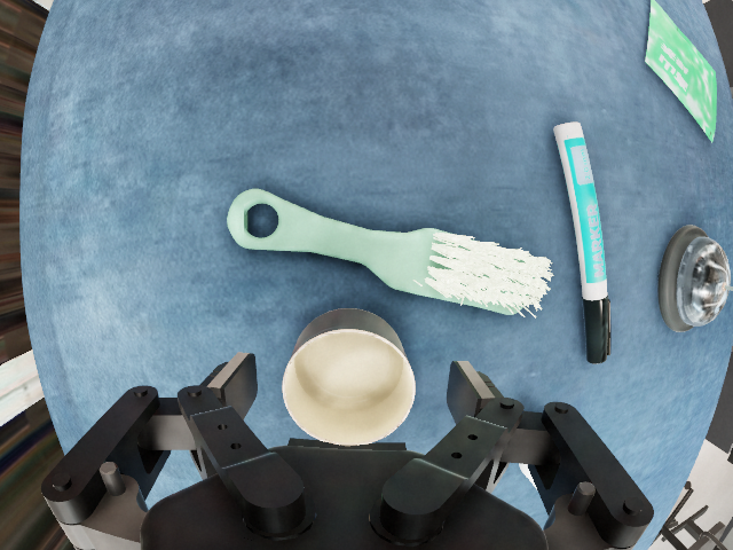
**sideways move needed to align with the silver call bell at pixel <684, 304> (cm)? Just the number. Use signs: + is right.**
22.7

**Are my finger tips less than 4 cm off from the light green brush at pixel <396, 258>?**
nope

**Which way is the green packet at pixel <692, 68> from the fingertips, left or right, and how far (cm)? Just the number. Count right as positive.**
27.8

**remaining TCP advance to the silver call bell at pixel <684, 304> (cm)? Just the number.**
1.6

